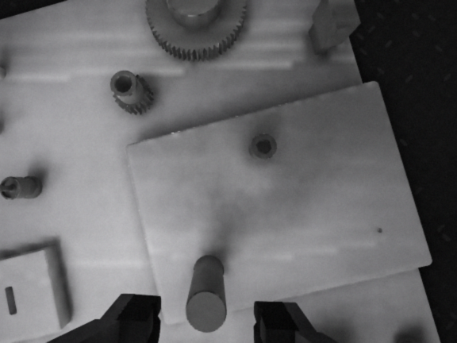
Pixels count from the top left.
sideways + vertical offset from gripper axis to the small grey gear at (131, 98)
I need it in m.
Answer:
0.045 m left and 0.099 m up
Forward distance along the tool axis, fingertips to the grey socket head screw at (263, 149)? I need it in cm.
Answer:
2.5 cm
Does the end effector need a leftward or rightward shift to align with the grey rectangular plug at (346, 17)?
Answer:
right
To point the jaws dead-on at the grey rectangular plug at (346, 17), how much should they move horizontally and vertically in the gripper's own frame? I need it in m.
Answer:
0.071 m right and 0.136 m up
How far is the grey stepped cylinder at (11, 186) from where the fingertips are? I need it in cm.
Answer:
13.1 cm
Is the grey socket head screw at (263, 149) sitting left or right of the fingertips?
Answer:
right
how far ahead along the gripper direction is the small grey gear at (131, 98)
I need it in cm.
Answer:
3.2 cm
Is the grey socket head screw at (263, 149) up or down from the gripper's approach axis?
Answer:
up
